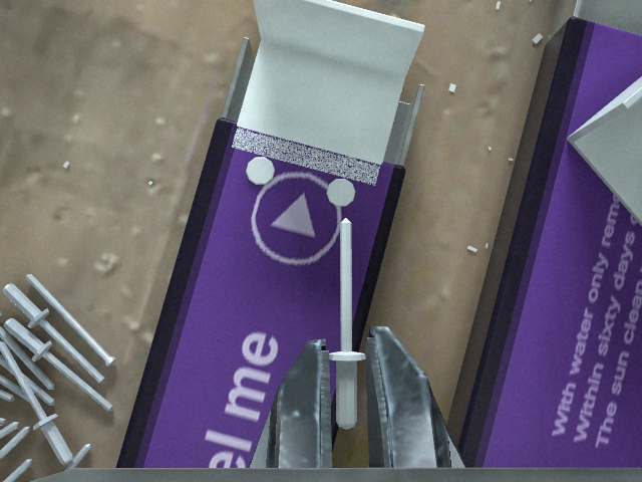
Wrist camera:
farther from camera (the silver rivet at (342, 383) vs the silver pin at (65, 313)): The silver pin
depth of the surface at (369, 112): 0.185 m
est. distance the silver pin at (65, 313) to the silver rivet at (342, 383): 0.108 m
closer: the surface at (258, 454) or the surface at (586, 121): The surface at (258, 454)
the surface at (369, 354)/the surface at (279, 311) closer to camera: The surface at (369, 354)
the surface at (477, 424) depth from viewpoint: 0.178 m
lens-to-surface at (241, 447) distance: 0.177 m
